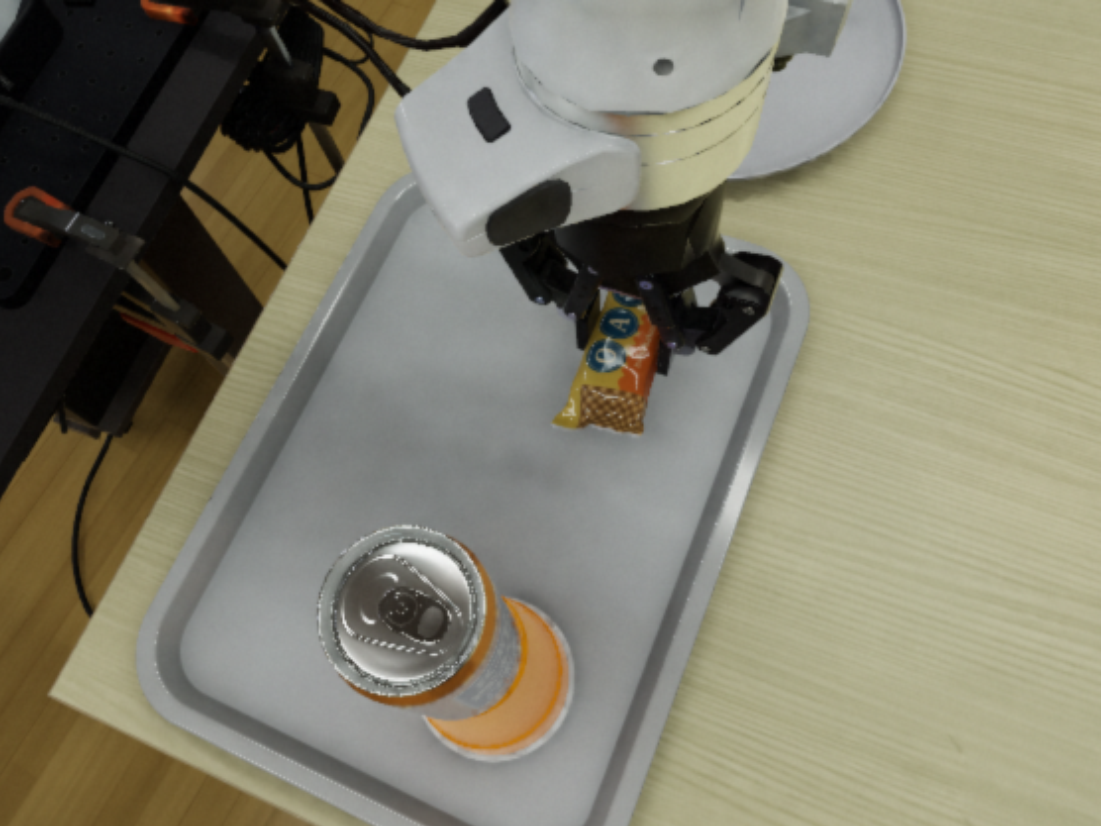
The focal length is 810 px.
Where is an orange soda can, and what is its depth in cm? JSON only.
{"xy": [399, 644], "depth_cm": 25.1}
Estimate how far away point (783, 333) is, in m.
0.50
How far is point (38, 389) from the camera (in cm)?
48.7
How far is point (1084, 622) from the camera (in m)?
0.44
